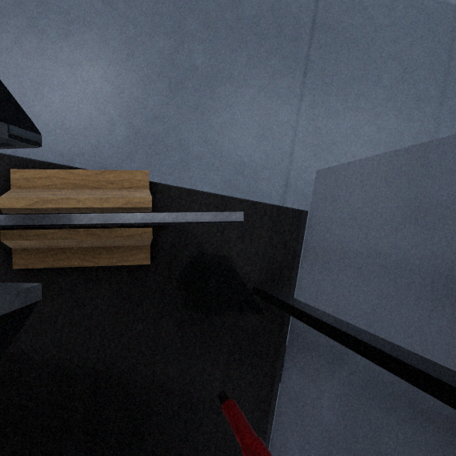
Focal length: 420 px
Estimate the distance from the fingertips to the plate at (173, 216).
around 63mm

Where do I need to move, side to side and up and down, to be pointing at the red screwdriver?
91mm right and 84mm down

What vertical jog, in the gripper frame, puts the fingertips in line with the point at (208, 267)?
46mm down

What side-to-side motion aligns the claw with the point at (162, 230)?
8mm right

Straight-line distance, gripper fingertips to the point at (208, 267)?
around 235mm

